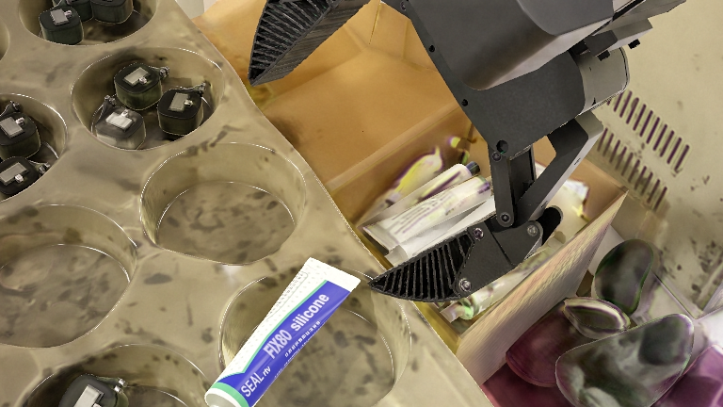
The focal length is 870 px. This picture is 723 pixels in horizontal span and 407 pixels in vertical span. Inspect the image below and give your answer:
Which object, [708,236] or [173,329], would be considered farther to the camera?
[708,236]

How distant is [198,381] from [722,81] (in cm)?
45.8

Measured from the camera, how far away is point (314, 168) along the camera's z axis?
71.4 cm

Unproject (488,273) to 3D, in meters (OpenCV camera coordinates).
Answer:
(0.053, 0.030, 0.365)

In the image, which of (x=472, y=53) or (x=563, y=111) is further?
(x=563, y=111)

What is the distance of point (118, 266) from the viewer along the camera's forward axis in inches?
21.88

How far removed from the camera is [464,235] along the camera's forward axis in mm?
372

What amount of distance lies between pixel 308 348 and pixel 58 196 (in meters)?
0.185

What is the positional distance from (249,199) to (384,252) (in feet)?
0.576

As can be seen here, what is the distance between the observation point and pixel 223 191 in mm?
602

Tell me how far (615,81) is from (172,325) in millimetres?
279

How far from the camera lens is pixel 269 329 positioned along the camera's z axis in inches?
18.65

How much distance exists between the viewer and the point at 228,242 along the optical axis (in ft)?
1.880

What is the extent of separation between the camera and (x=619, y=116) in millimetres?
788

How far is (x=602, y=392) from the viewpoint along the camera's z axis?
693mm

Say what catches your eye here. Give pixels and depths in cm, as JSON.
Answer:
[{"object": "small black-topped component", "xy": [187, 113], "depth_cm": 61.5}, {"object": "white tube", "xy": [396, 227], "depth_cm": 72.5}]

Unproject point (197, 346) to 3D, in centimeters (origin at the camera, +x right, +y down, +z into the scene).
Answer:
(-9.1, 7.9, 48.2)

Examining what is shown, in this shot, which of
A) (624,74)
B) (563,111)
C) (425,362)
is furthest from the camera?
(425,362)
